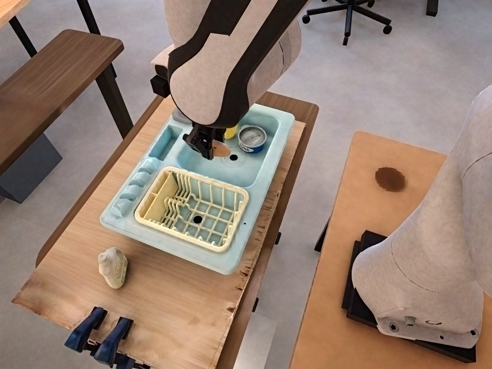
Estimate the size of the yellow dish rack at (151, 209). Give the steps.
Physical size ≈ 18.3 cm
Edge pixels: (148, 189), (238, 223)
Apparent size = sqrt((238 - 148)^2 + (223 - 189)^2) = 96 px
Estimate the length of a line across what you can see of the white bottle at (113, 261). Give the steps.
Physical size ≈ 6.7 cm
Edge pixels: (109, 285), (116, 247)
Apparent size = sqrt((116 - 109)^2 + (285 - 247)^2) = 39 px
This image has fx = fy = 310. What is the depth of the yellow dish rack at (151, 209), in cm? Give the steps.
Depth = focal length * physical size / apparent size = 310 * 18.3 / 96 = 59.1 cm
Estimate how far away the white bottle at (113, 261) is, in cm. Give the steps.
Depth = focal length * physical size / apparent size = 310 * 6.7 / 39 = 53.3 cm
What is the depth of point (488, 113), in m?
0.316
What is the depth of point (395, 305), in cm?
48.2
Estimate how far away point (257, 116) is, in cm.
73.1
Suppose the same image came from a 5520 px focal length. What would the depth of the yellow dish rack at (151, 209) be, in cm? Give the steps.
Depth = focal length * physical size / apparent size = 5520 * 18.3 / 96 = 1052.2 cm
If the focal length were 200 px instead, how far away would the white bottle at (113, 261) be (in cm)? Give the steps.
Depth = focal length * physical size / apparent size = 200 * 6.7 / 39 = 34.4 cm
